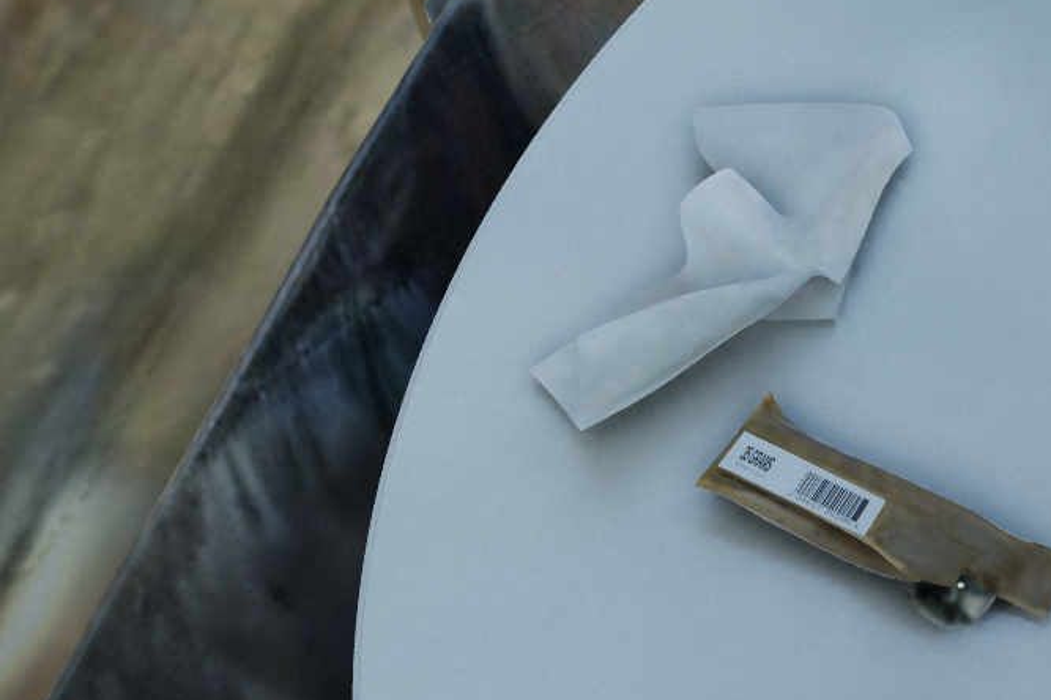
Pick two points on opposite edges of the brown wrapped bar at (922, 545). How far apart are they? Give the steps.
Physical size ≈ 13.7 cm
Endpoints: (731, 440), (1046, 614)
Size in pixels = √((1046 - 731)² + (614 - 440)²) = 360 px
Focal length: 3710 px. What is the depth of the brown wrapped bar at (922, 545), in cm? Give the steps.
Depth = focal length · physical size / size in pixels = 3710 · 13.7 / 360 = 141.2 cm
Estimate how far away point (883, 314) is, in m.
1.38
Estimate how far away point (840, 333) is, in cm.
138.7
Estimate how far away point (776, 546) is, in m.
1.36
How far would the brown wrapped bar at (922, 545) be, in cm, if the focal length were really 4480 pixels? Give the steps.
Depth = focal length · physical size / size in pixels = 4480 · 13.7 / 360 = 170.5 cm
